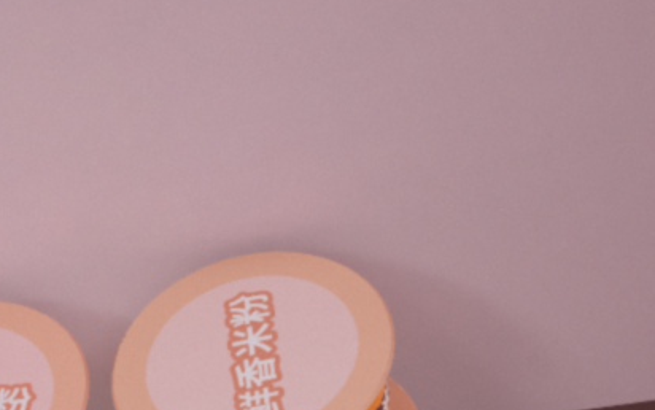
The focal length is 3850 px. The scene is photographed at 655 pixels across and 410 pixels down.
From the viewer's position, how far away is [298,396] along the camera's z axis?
1.915m

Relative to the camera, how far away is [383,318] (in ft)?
6.363

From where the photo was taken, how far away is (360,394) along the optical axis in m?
1.907

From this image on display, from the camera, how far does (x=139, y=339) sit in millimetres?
1965

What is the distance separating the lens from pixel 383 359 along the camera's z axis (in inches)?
75.60

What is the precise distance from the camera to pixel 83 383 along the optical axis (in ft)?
6.404

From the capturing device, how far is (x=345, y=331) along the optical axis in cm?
193.9
